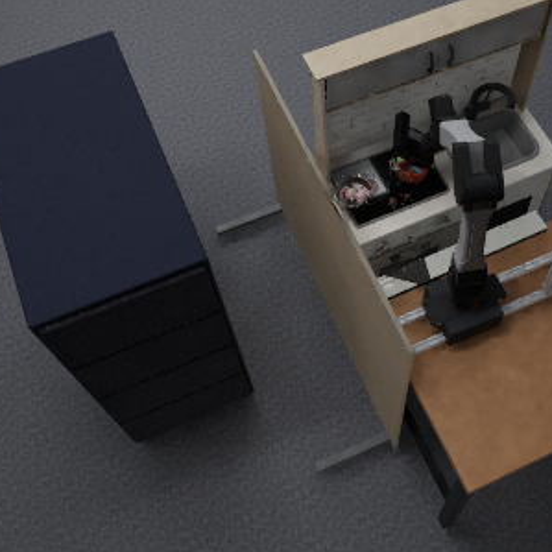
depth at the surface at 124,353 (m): 1.8
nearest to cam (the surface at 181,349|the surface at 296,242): surface at 181,349
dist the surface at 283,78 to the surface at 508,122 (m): 1.2
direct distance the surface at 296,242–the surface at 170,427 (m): 0.8
